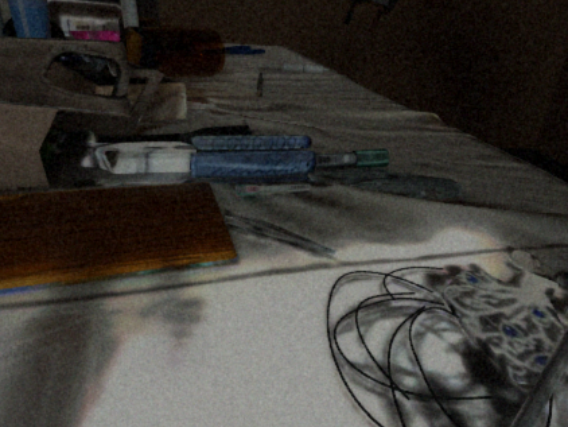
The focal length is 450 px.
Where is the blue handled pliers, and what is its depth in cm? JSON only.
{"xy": [229, 158], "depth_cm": 37.6}
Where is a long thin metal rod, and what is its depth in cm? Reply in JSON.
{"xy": [551, 375], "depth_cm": 18.5}
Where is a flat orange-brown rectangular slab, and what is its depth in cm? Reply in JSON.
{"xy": [160, 237], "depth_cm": 28.1}
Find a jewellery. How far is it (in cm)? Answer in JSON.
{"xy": [477, 299], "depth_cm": 25.1}
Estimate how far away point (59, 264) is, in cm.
24.7
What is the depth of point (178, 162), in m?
0.369
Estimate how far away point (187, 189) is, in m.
0.347
